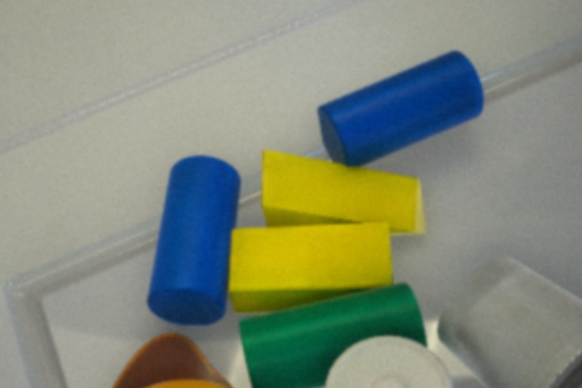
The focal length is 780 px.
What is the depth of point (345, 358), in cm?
23.5
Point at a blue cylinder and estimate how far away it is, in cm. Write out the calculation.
Position in the image: (368, 115)
Edges: (324, 143), (479, 78)
Apparent size = √((479 − 324)² + (143 − 78)²) = 168 px
Real size ≈ 6.6 cm
Depth = focal length × real size / apparent size = 780 × 6.6 / 168 = 30.6 cm
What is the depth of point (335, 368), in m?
0.234
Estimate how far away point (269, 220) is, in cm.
30.3
